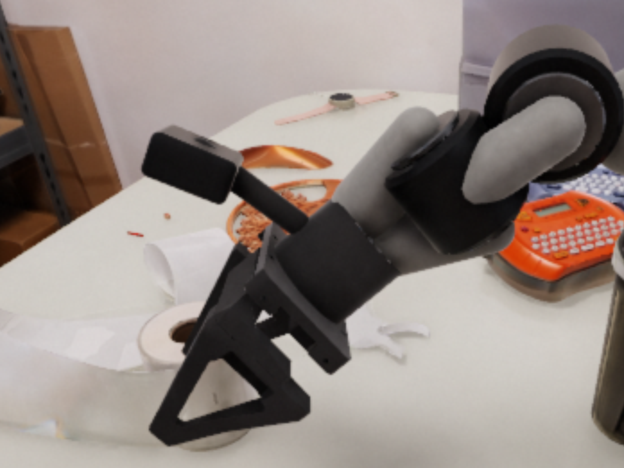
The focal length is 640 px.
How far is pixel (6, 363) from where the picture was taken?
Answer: 50.3 cm
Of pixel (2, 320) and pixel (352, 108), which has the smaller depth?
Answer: pixel (2, 320)
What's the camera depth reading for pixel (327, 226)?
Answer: 33.4 cm
